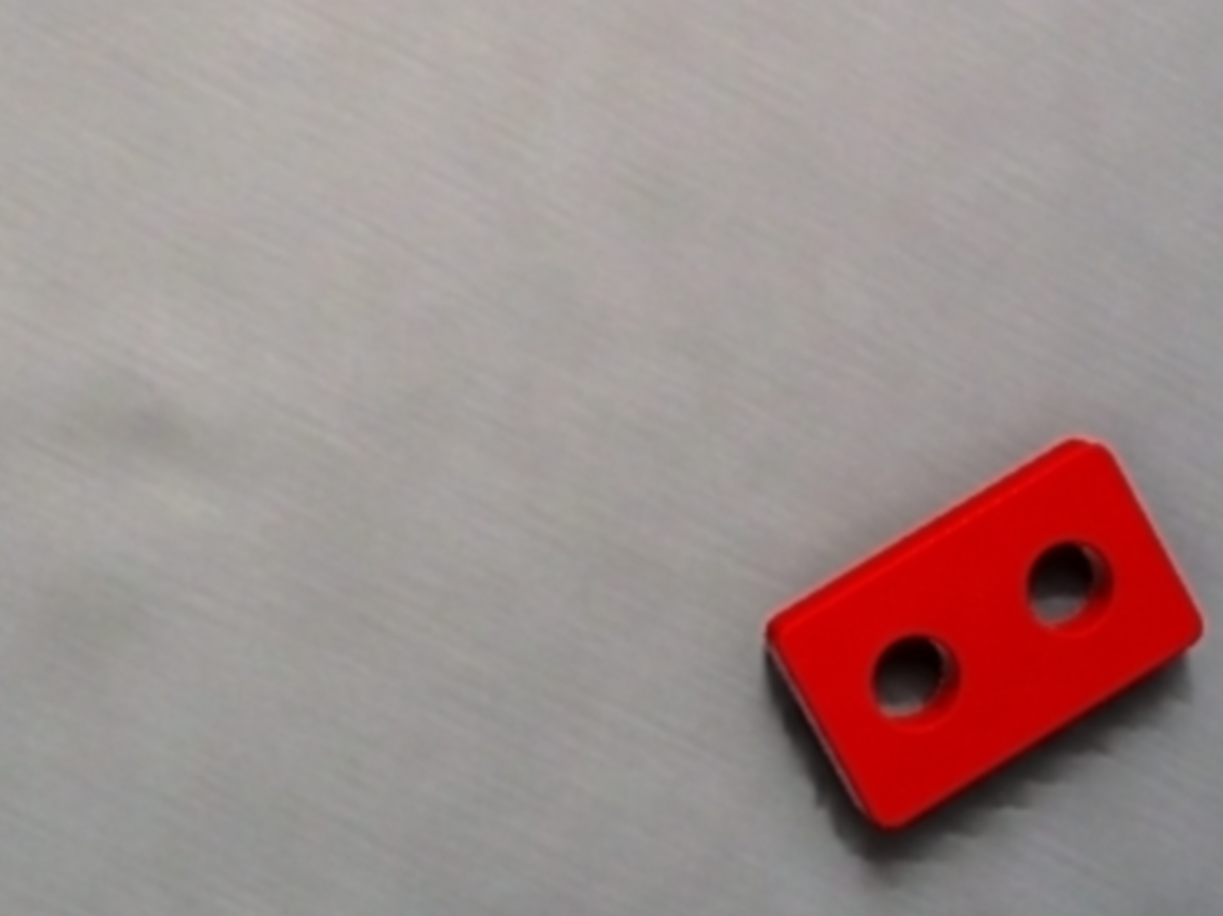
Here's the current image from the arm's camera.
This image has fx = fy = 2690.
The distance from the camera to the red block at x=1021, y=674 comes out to 29.3 centimeters.
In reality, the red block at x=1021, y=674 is 2.6 centimeters wide.
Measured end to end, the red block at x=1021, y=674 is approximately 4.3 centimeters.
